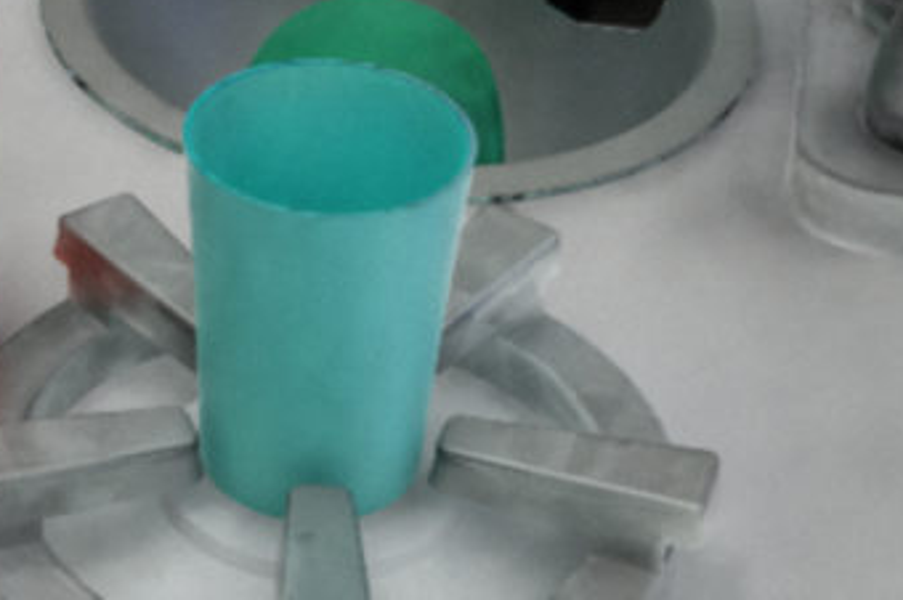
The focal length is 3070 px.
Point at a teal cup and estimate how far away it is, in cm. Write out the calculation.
Location: (293, 173)
Edges: (193, 289), (448, 289)
Apparent size = 448 - 193 = 255 px
True size ~ 4.3 cm
Depth = focal length * true size / apparent size = 3070 * 4.3 / 255 = 51.8 cm
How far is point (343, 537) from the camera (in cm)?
50.9
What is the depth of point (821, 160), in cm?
63.2
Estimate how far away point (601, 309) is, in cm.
61.0
